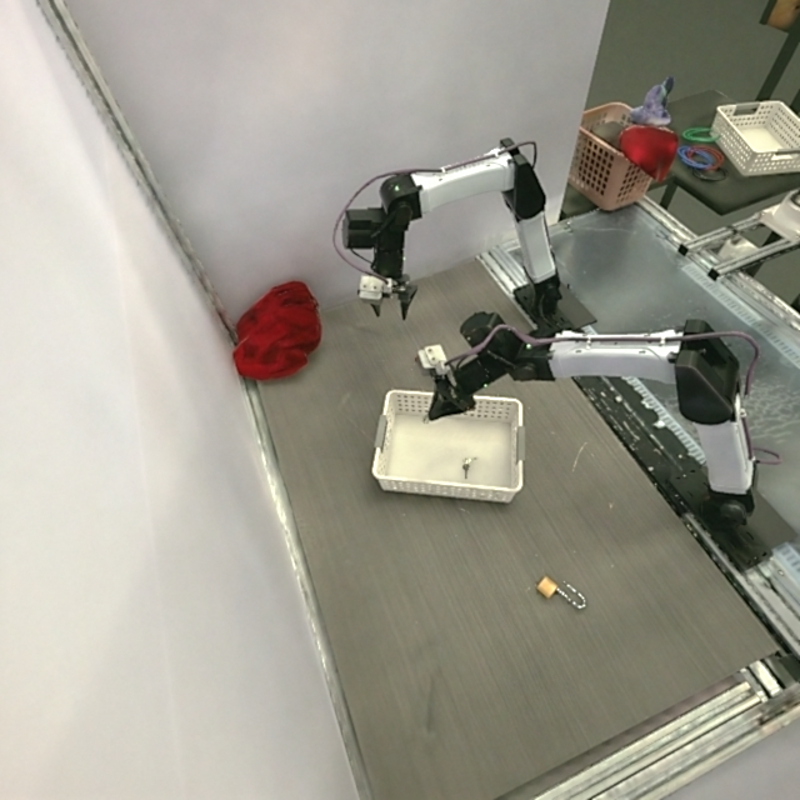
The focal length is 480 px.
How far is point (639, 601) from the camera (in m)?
0.851
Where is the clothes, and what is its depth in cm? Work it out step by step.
Position in the image: (654, 151)
Edge pixels: (634, 108), (671, 164)
Apparent size = √((671 − 634)² + (164 − 108)²) = 67 px
Physical size ≈ 19.3 cm
Distance from the camera = focal length × physical size / apparent size = 480 × 19.3 / 67 = 138.3 cm
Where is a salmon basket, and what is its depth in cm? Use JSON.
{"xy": [619, 160], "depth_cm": 133.0}
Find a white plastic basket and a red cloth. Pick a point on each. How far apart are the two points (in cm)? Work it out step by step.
White plastic basket: at (440, 465), depth ≈ 102.5 cm
Red cloth: at (266, 355), depth ≈ 115.9 cm
Difference across the image ≈ 48.2 cm
Depth difference = 115.9 − 102.5 = 13.4 cm
Distance = √(difference across the image² + depth difference²) = √(48.2² + 13.4²) = 50.0 cm
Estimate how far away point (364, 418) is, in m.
1.110
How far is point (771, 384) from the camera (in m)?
1.080
